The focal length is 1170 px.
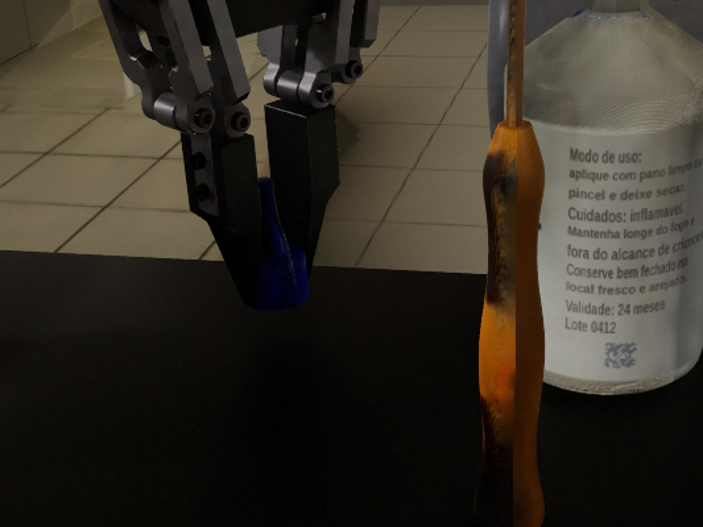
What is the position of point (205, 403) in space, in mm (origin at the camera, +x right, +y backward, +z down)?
(-44, -349, 42)

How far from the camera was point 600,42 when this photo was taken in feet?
1.014

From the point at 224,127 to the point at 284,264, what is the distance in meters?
0.054

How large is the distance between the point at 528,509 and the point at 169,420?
11.5 cm

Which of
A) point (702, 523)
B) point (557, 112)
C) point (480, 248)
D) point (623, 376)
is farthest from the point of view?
point (480, 248)

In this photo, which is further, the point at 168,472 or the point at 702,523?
the point at 168,472

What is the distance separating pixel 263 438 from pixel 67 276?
0.140m

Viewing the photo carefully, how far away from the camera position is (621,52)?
0.306 m

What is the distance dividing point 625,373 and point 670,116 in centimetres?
7.5

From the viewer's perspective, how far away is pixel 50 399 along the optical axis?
0.355m

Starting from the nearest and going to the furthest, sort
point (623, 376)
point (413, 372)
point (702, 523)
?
point (702, 523) < point (623, 376) < point (413, 372)

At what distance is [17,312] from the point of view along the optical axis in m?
0.410

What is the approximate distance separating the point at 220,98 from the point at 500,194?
0.115 meters

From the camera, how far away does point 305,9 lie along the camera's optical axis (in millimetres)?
343

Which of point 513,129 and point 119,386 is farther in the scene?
point 119,386

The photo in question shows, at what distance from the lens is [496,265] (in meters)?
0.254

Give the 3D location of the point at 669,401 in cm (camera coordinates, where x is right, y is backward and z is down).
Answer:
(9.1, -33.6, 3.9)

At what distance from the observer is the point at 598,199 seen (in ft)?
1.026

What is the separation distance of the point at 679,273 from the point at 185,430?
0.146 metres

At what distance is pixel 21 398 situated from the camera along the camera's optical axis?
35.7 cm

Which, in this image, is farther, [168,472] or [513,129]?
[168,472]

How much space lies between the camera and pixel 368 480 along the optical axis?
310mm

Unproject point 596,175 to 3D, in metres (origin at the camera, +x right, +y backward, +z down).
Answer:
(0.065, -0.310, -0.023)
